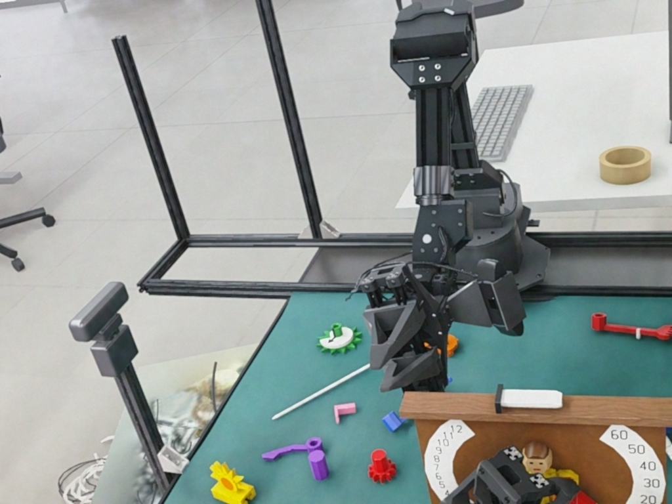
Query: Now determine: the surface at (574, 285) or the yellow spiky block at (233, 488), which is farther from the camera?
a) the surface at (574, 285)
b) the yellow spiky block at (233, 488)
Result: a) the surface at (574, 285)
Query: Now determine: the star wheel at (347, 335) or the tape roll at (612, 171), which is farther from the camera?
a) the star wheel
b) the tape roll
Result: b) the tape roll
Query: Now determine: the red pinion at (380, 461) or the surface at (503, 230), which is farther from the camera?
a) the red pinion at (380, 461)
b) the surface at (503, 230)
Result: b) the surface at (503, 230)
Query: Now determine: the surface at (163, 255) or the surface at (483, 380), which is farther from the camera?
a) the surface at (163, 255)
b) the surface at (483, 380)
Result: a) the surface at (163, 255)
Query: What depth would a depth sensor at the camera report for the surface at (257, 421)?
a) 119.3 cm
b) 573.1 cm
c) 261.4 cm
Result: a) 119.3 cm
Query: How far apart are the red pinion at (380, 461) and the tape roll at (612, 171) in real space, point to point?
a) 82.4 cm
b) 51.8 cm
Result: a) 82.4 cm
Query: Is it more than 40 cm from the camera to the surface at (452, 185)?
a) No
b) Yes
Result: b) Yes
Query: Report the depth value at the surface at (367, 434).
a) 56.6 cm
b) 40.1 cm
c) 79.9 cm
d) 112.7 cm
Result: d) 112.7 cm
